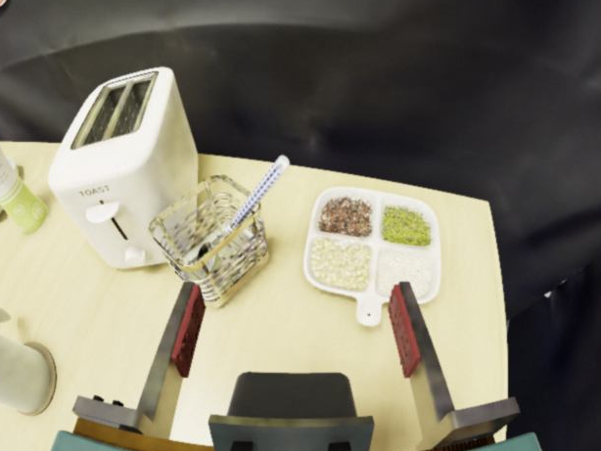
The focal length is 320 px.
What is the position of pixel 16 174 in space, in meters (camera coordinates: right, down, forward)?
(-0.441, -0.080, 0.352)

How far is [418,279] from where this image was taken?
13.58 inches

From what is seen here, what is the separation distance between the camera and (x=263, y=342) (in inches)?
12.60

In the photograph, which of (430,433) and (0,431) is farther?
(0,431)

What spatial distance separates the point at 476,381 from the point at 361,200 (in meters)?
0.27

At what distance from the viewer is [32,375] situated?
9.63 inches

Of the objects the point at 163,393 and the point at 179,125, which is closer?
the point at 163,393

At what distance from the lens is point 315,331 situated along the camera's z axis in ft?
1.08

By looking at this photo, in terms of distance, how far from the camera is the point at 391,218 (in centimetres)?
39.7

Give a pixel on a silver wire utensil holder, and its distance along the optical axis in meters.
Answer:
(229, 265), 0.305 meters

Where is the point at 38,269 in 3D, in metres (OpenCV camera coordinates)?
(-0.394, 0.065, 0.365)

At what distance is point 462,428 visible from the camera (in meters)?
0.07

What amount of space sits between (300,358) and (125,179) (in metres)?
0.24

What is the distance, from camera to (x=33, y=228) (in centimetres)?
39.9

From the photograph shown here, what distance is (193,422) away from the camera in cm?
26.6

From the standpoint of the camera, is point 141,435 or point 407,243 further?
point 407,243

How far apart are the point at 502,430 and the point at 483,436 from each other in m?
0.28

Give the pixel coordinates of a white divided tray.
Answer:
[364,300]

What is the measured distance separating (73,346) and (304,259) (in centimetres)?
30.8

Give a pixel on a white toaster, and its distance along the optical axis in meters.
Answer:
(118, 189), 0.260 meters
